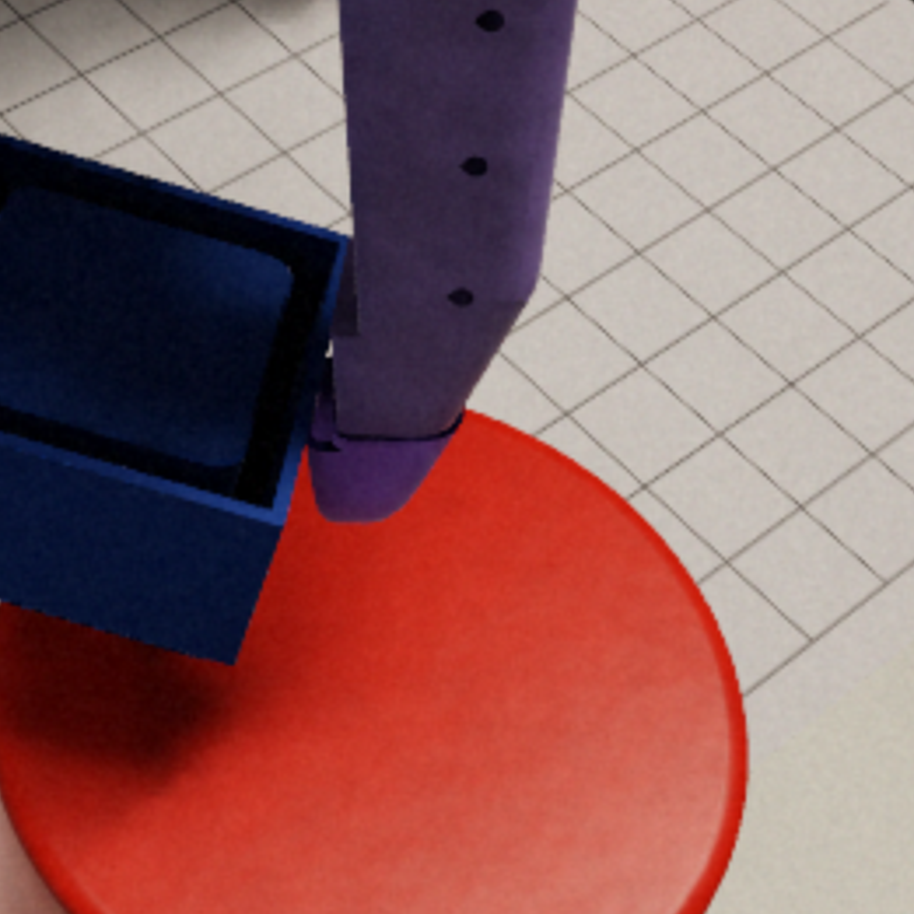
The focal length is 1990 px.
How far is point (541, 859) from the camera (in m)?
0.163
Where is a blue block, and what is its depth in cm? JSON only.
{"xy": [43, 372], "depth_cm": 14.2}
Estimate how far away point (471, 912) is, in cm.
16.0
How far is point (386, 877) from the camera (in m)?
0.161
